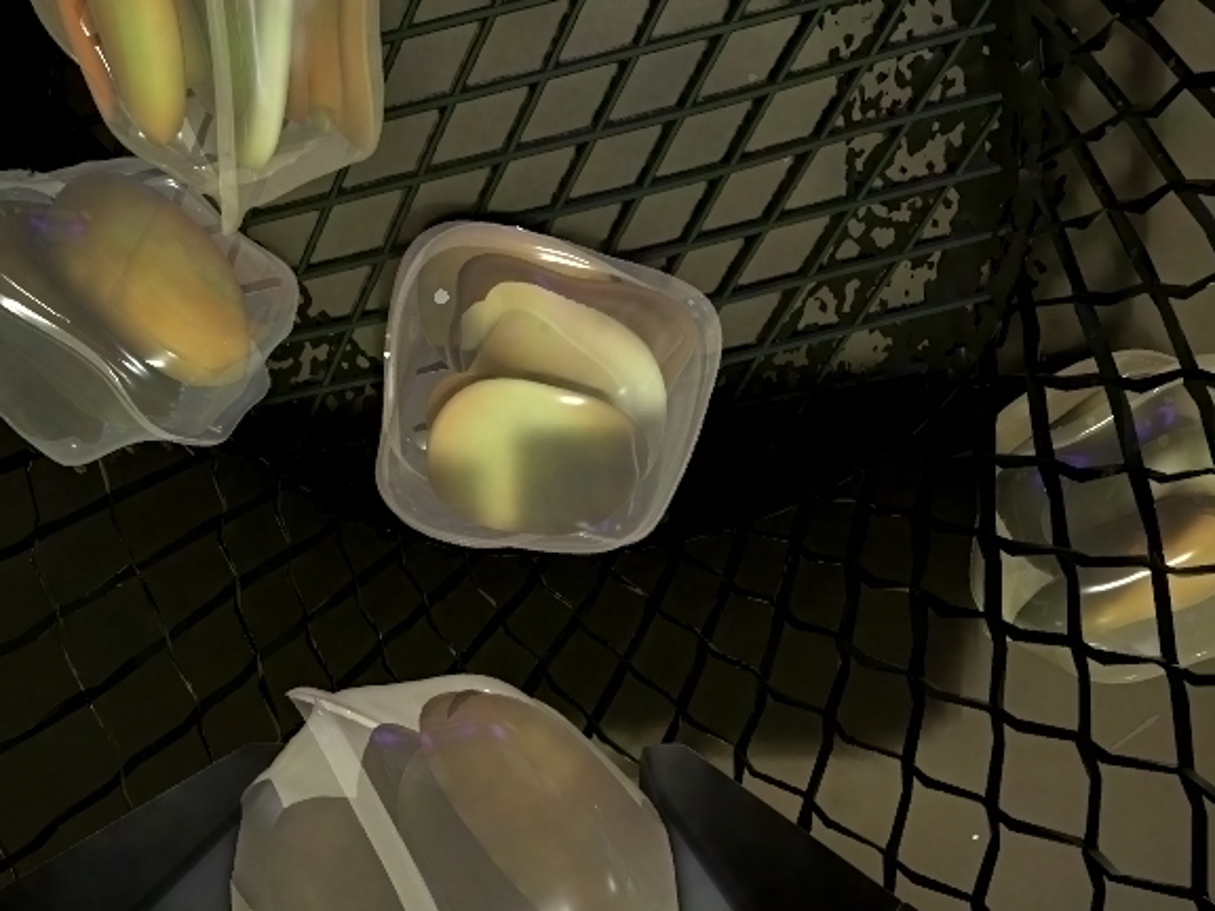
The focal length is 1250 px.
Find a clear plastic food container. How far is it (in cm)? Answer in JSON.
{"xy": [62, 294], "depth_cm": 12.8}
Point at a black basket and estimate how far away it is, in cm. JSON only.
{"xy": [762, 498], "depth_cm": 17.7}
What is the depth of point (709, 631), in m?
0.167
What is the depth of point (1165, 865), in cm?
22.0
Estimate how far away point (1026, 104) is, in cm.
14.7
